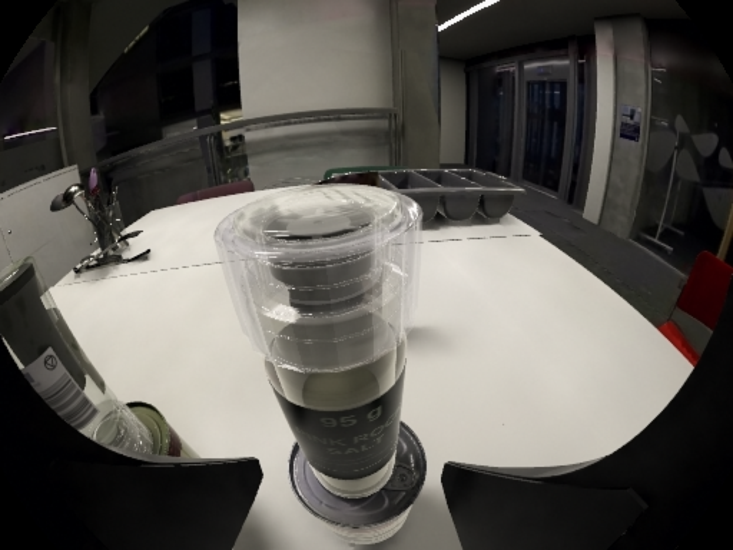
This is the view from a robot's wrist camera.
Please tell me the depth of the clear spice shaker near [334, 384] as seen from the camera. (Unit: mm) Its depth is about 62 mm.
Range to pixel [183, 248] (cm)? Roughly 67.4 cm from the viewpoint.
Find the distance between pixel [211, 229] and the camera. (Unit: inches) 31.0 in from the camera.
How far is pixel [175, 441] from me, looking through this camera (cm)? I'd estimate 13.6 cm.
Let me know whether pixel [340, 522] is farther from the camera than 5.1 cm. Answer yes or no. yes
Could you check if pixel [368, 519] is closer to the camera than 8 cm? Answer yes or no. no
